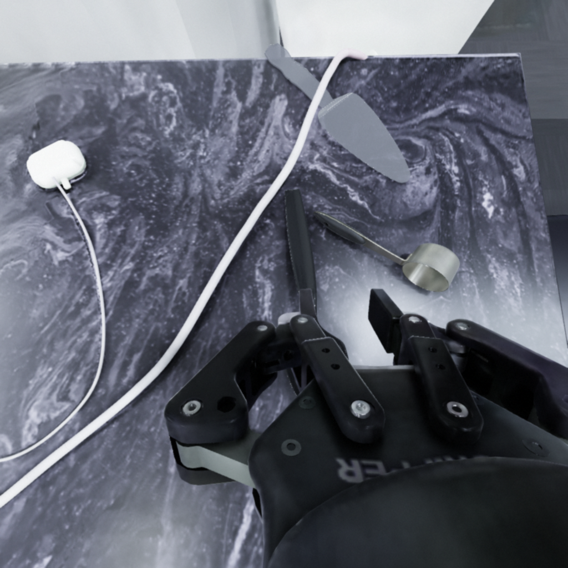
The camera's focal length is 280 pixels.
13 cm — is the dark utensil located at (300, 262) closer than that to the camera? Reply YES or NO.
NO
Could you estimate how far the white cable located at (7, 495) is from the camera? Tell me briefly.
I'd estimate 24.1 cm.
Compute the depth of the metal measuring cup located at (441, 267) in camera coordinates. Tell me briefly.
Roughly 23.2 cm.
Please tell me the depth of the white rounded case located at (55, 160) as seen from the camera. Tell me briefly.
Somewhere near 29.9 cm.
